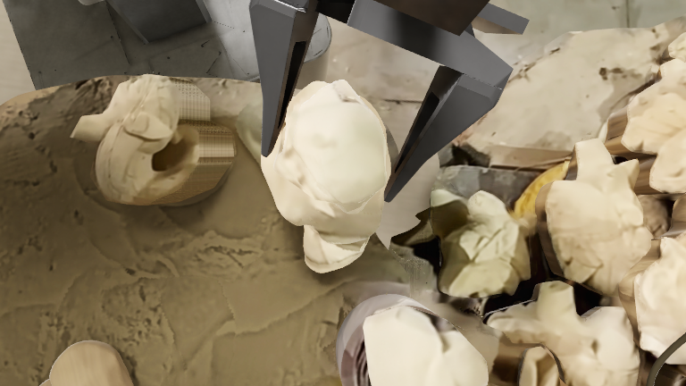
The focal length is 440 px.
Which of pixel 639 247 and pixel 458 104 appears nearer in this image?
pixel 458 104

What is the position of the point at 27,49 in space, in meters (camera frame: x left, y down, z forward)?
(0.524, -0.238, 0.734)

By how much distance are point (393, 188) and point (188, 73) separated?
2.072 ft

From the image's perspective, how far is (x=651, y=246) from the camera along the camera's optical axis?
1.267ft

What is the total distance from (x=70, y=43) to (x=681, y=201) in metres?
0.873

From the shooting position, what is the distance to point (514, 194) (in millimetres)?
523

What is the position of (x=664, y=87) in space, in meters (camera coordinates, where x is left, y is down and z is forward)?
(-0.357, -0.118, 0.492)

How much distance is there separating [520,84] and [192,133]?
41.2 centimetres

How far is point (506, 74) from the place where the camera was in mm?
182

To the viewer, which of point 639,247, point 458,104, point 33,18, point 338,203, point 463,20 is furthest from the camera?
point 33,18

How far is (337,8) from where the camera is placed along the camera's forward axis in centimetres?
21.9

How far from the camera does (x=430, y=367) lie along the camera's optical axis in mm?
287

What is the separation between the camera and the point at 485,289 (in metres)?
0.420

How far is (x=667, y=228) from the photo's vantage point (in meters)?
0.442

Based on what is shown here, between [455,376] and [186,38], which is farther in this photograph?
[186,38]

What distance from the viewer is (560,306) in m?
0.394

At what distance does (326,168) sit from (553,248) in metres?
0.334
